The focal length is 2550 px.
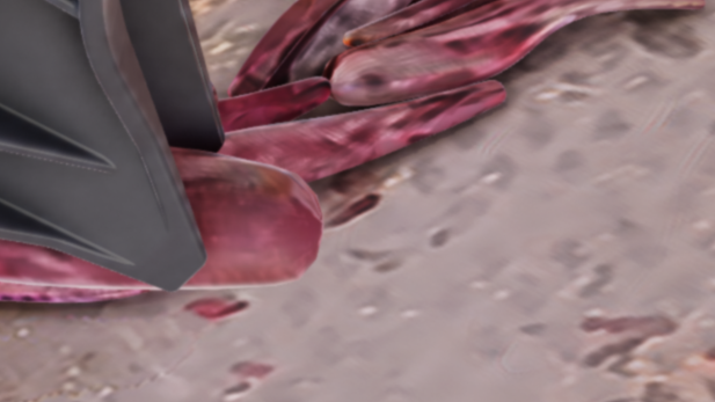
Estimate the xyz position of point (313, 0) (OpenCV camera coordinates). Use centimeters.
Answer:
(-1.7, -7.8, 99.7)

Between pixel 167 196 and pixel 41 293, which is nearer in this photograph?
pixel 167 196

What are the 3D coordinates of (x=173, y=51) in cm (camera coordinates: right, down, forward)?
(-3.6, -2.9, 49.8)

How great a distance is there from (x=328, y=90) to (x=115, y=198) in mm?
470

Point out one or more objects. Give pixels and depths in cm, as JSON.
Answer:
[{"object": "dried red chili", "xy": [363, 36], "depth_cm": 95.3}]

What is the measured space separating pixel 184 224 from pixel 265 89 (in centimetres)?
47.3

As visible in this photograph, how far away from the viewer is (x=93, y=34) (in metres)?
0.43

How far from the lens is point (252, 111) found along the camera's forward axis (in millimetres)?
944

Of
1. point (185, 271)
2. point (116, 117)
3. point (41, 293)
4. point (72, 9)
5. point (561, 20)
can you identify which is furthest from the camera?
point (561, 20)

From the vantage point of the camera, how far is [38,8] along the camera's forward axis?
1.450ft

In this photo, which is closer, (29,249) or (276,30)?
(29,249)

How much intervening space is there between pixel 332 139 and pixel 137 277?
43.4 cm

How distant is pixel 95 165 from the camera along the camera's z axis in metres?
0.47

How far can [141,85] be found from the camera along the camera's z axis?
457 millimetres

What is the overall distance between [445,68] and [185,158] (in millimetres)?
454

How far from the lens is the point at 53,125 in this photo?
463 mm

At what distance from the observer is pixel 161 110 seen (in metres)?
0.51

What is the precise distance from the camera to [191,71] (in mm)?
501
